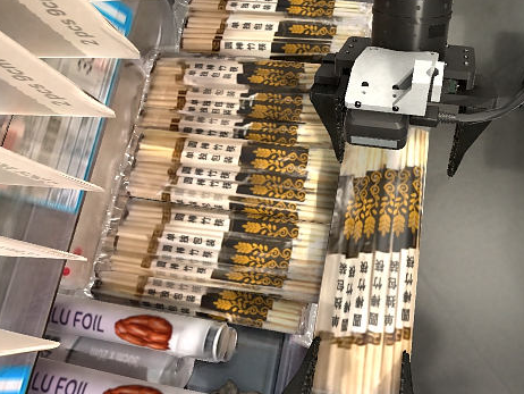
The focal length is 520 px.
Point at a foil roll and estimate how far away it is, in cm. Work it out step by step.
Pixel: (191, 341)
Opposite edges: (135, 346), (142, 309)
Size in pixels = √((142 - 135)² + (346 - 309)²) = 38 px
True size ≈ 3.3 cm
Depth = focal length · true size / size in pixels = 520 · 3.3 / 38 = 45.2 cm
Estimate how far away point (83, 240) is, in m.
0.488
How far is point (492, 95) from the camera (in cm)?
37.3
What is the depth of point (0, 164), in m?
0.135
